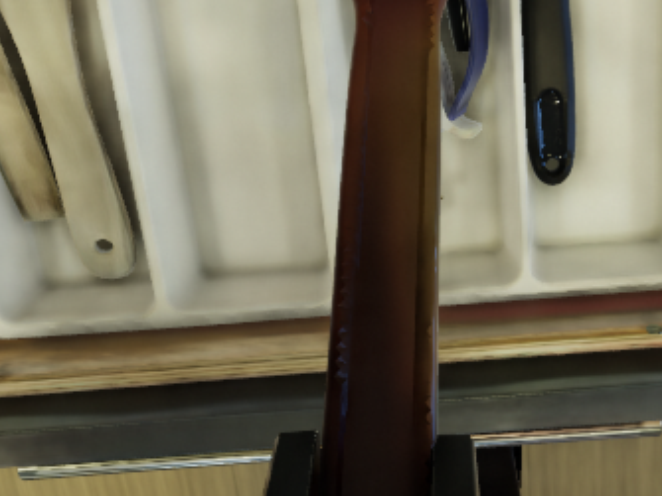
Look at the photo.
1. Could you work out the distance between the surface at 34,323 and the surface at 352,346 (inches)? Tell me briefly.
Looks like 13.3 inches.
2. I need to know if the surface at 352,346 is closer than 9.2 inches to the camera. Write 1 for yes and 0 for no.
1
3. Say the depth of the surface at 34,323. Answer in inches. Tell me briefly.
Roughly 16.3 inches from the viewpoint.
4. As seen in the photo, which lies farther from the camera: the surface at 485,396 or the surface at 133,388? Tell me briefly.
Probably the surface at 133,388.
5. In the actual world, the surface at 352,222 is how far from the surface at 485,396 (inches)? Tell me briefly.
Somewhere around 8.9 inches.
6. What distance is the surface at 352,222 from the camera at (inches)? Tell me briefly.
It's roughly 4.8 inches from the lens.
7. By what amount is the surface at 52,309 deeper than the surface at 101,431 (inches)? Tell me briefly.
Looks like 2.9 inches.
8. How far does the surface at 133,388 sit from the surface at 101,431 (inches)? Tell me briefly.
~1.2 inches
